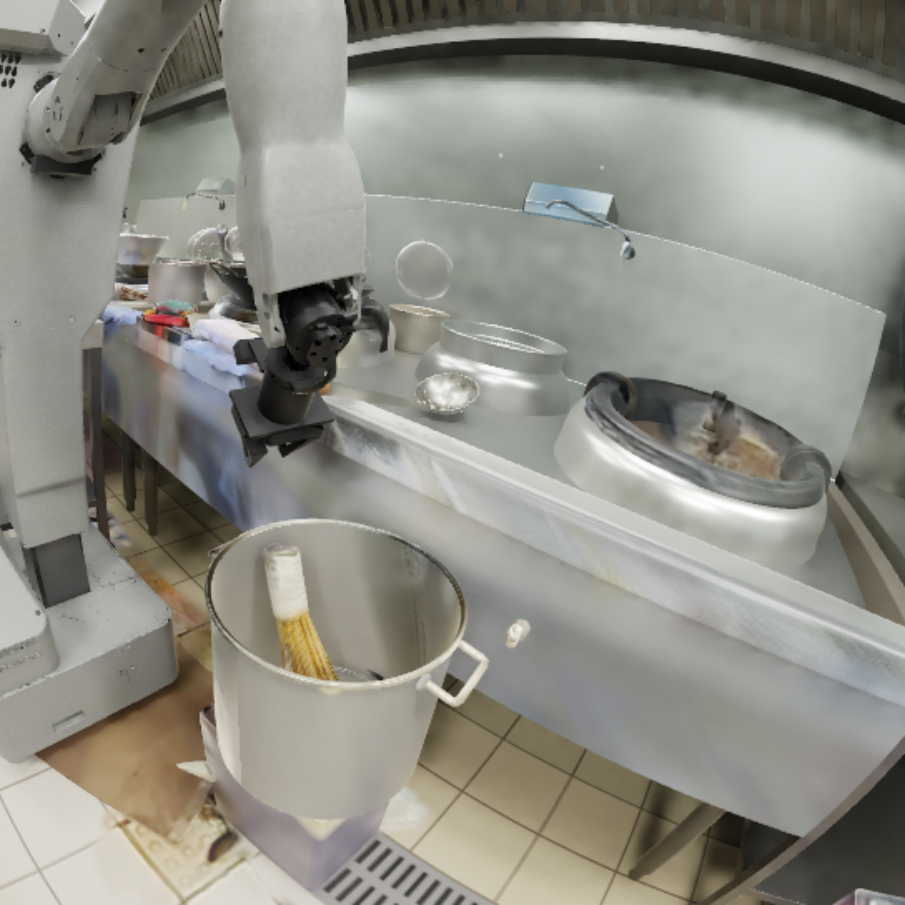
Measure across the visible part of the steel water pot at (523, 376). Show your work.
True size ≈ 35.4 cm
Opposite edges: (427, 350), (568, 385)
Apparent size = √((568 − 427)² + (385 − 350)²) = 145 px
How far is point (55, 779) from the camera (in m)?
0.64
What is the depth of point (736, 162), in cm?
108.5
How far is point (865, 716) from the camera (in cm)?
33.7
